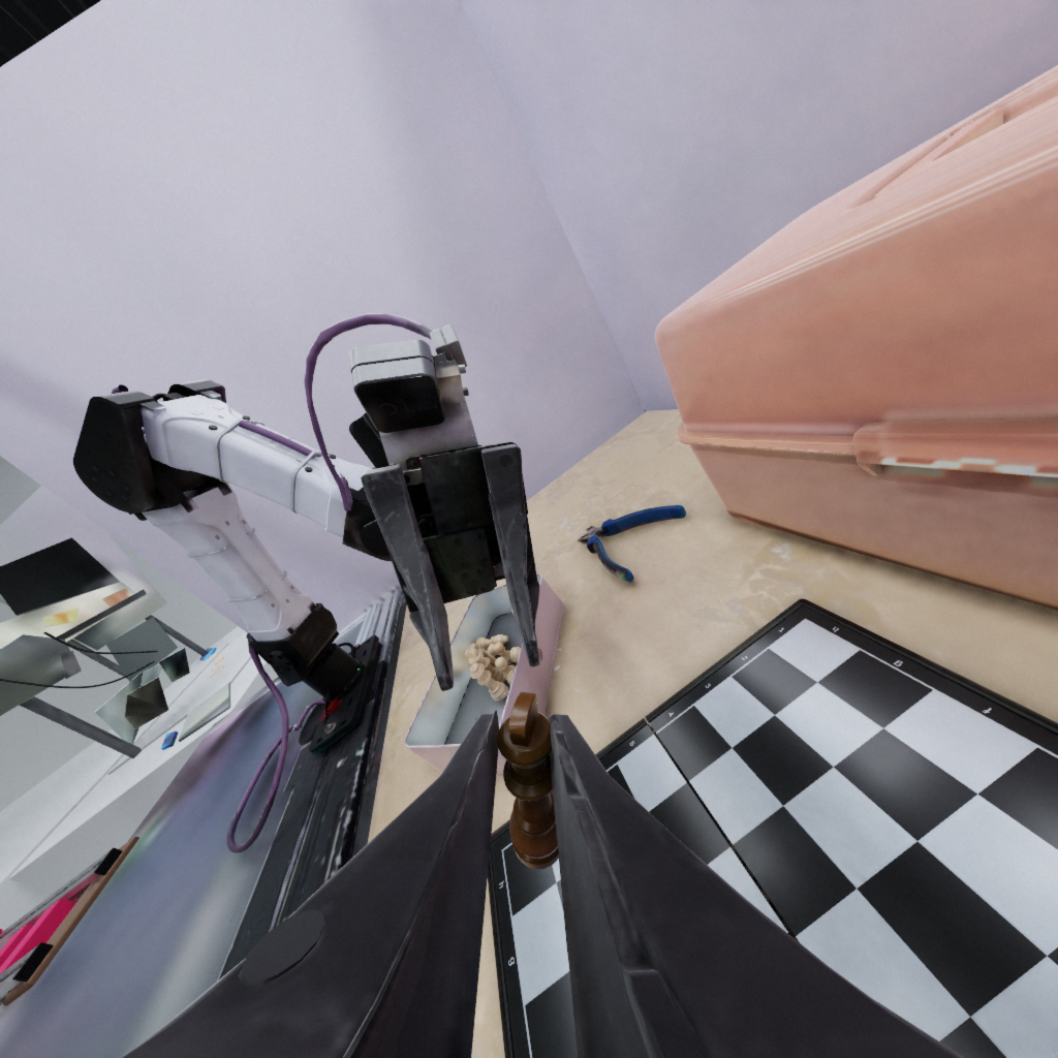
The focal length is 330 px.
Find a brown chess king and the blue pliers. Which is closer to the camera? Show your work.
Brown chess king: at (530, 730), depth ~ 9.2 cm
Blue pliers: at (609, 530), depth ~ 45.8 cm
Depths: 9.2 < 45.8
Answer: brown chess king
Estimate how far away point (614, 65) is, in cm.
40.9
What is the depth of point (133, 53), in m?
0.472
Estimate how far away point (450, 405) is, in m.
0.215
